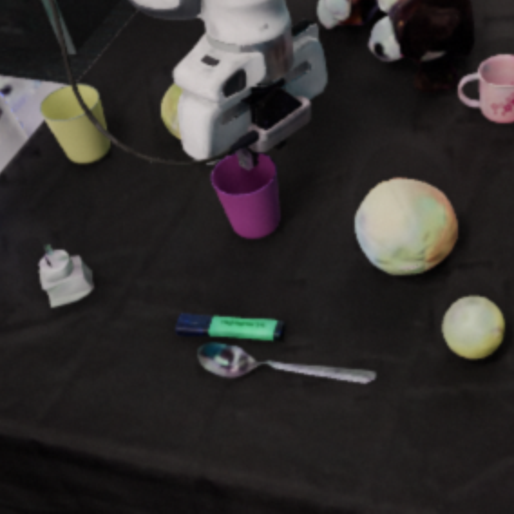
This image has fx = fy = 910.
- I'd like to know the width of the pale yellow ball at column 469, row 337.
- About 0.06 m.
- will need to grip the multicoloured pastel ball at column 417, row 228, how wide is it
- About 0.11 m.
